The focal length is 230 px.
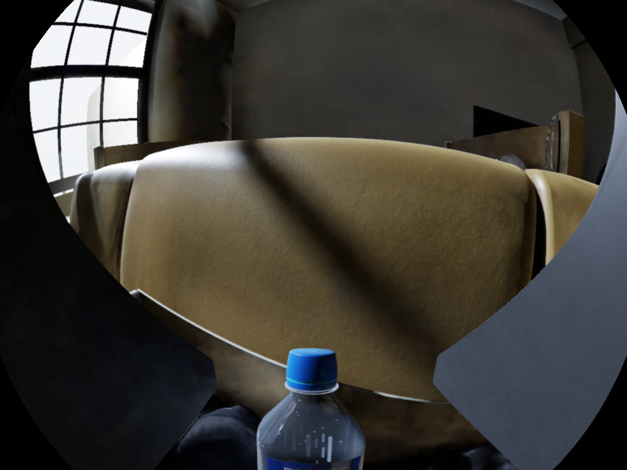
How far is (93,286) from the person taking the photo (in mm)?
24

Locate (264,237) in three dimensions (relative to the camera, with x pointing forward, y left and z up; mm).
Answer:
(202, 44, -2)

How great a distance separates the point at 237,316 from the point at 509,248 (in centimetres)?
25.0

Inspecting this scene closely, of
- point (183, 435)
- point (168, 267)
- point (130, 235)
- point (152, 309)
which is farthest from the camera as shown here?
point (130, 235)

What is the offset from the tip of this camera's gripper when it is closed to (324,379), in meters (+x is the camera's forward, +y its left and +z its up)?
(0.046, -0.001, -0.033)

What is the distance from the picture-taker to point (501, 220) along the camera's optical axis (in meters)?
0.149

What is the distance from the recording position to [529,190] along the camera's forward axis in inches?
5.75

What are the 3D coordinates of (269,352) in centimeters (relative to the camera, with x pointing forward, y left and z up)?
(18.5, 3.9, -10.4)

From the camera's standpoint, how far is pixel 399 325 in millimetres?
159

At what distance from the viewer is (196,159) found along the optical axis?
25.4 centimetres

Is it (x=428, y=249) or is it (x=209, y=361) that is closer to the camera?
(x=209, y=361)

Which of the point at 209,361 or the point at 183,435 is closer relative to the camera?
the point at 209,361

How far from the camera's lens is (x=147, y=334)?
0.035 meters

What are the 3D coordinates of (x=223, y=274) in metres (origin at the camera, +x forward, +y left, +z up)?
(0.213, 0.088, -0.039)

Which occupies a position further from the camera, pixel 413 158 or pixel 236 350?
pixel 413 158

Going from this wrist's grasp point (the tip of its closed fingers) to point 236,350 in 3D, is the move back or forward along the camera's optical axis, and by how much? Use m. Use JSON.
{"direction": "forward", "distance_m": 0.086}

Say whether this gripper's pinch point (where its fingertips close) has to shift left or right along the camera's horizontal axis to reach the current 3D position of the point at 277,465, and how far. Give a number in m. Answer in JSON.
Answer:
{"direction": "left", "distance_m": 0.023}

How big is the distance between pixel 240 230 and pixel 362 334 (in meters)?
0.142

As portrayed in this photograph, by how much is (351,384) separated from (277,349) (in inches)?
2.74

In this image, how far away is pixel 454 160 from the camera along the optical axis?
17.3cm

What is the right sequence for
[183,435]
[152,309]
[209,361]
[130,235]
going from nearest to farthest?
1. [209,361]
2. [183,435]
3. [152,309]
4. [130,235]

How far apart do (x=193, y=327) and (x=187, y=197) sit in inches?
6.13

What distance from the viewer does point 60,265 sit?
0.018 m

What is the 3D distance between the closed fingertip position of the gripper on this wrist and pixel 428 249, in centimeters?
13.4

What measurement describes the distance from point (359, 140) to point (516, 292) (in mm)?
203

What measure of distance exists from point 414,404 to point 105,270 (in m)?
0.175

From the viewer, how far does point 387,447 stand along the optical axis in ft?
0.432
